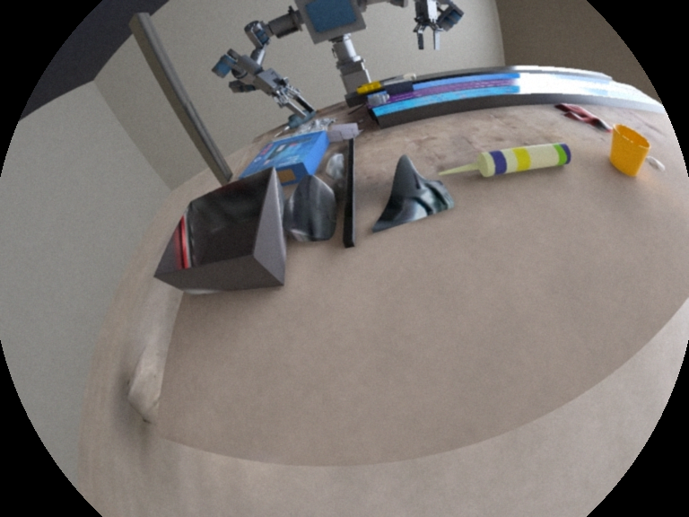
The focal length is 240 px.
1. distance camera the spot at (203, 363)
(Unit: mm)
roughly 334 mm
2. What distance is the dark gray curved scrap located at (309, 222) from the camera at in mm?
roughly 425 mm
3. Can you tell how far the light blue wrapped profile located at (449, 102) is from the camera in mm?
roughly 553 mm
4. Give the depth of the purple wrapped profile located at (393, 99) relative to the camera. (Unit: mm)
roughly 669 mm
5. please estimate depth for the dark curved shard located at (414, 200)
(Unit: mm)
roughly 387 mm
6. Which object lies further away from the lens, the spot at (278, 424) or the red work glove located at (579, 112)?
the red work glove located at (579, 112)
